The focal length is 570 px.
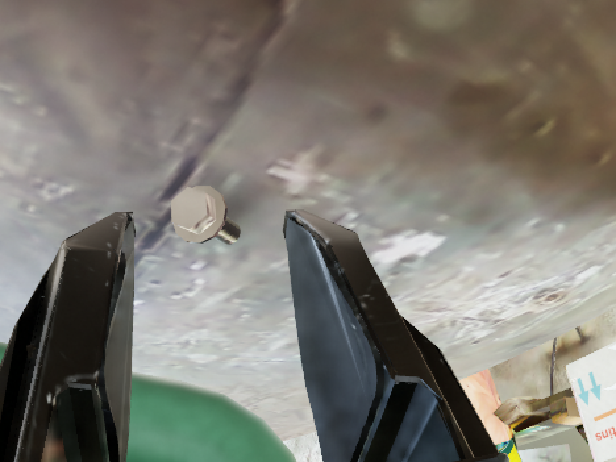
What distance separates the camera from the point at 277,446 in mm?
149

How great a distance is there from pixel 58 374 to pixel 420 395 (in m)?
0.038

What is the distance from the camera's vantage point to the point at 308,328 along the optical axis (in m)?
0.091

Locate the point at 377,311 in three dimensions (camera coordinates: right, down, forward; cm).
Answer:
(0.9, 1.0, 6.9)

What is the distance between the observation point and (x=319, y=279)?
0.085m

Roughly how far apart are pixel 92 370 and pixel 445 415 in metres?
0.036

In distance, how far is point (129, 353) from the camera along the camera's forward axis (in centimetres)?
8.5

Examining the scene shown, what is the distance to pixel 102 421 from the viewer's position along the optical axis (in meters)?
0.056

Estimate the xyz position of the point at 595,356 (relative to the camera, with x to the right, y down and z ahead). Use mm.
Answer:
(531, 233, 942)

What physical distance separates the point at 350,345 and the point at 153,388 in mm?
97

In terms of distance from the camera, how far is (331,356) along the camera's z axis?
0.078 meters

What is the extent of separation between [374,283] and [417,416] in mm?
19

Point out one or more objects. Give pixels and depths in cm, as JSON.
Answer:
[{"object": "steel bolt", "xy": [202, 220], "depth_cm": 10.6}]

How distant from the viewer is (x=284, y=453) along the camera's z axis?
14.9 centimetres

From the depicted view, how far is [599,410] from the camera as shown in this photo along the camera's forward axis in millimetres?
906
